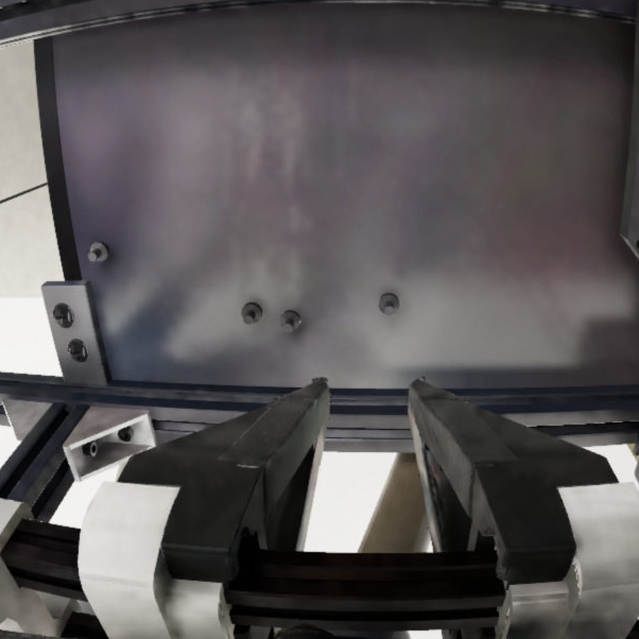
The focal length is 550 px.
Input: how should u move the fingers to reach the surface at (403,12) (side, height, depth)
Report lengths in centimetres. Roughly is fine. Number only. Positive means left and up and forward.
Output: -1, 12, 6
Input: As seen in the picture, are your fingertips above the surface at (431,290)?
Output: no
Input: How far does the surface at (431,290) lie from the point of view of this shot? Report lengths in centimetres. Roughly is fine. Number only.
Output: 21
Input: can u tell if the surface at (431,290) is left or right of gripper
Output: right
